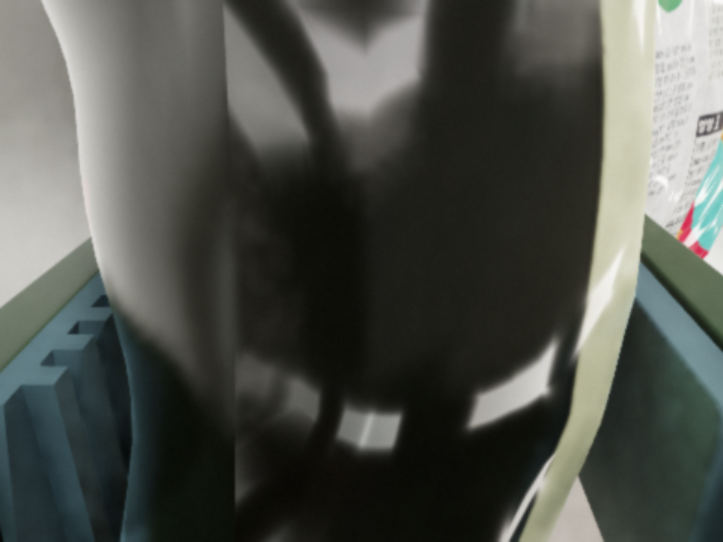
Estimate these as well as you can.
Can you tell me whether pixel (x=365, y=289) or pixel (x=720, y=124) is closer to the camera?
Pixel (x=365, y=289).

Looking at this photo, what's the depth of pixel (x=564, y=194)?
0.030 metres.

What's the camera's distance to pixel (x=176, y=21)?
0.028 metres.

How far do you reckon pixel (x=496, y=24) is from pixel (x=564, y=194)?
0.008 metres.

distance from camera to pixel (x=496, y=24)?
0.028 metres.

Report the depth value at pixel (x=42, y=441).
0.040 metres.

What's the camera's distance to pixel (x=283, y=381)?
0.026 metres.

